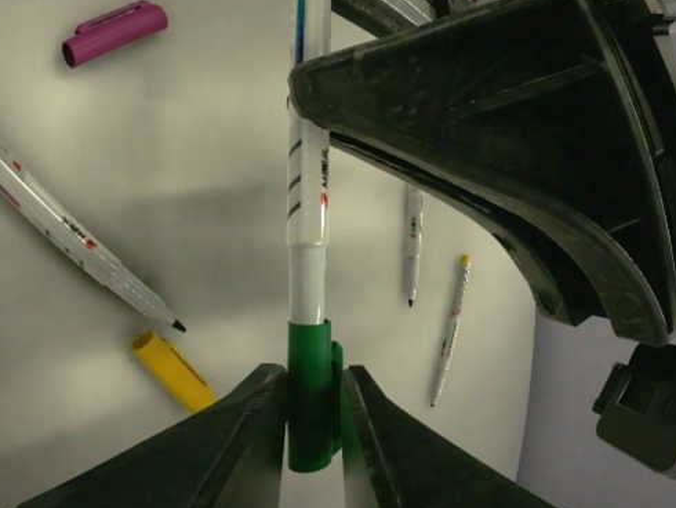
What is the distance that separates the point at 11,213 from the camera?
0.09 m

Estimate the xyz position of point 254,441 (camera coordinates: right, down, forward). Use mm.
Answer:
(-14, 32, 61)

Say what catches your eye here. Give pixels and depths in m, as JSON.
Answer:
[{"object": "purple pen cap", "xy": [115, 39], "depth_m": 0.105}, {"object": "yellow pen cap", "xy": [160, 355], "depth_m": 0.123}, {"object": "green pen cap", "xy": [317, 414], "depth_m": 0.092}, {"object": "white pen", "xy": [306, 250], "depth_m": 0.091}]

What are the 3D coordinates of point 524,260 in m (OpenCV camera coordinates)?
(0.062, 0.003, 0.120)

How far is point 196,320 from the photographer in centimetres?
14.7

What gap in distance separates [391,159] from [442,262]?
0.720 ft

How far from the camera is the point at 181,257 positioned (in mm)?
142

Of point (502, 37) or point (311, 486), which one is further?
point (311, 486)

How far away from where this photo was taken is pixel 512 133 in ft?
0.30

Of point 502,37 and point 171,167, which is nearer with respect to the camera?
point 502,37

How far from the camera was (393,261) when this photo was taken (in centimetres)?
25.2

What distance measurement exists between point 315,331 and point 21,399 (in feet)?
0.34

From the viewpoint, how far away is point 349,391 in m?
0.08

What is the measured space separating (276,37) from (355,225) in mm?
111

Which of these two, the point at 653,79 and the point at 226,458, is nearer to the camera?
the point at 226,458

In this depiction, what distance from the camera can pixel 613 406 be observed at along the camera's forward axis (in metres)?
0.11

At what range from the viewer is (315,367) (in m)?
0.09

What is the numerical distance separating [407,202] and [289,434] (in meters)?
0.20
